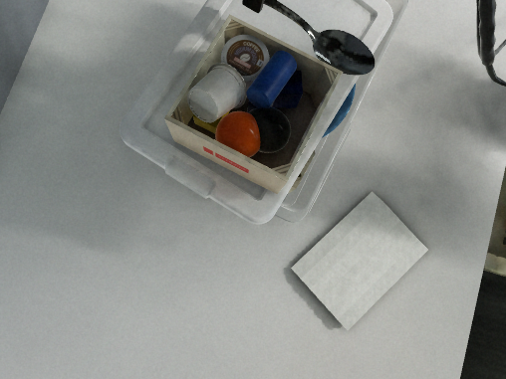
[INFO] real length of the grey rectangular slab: 0.17 m
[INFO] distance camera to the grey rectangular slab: 0.47 m
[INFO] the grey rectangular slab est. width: 0.12 m
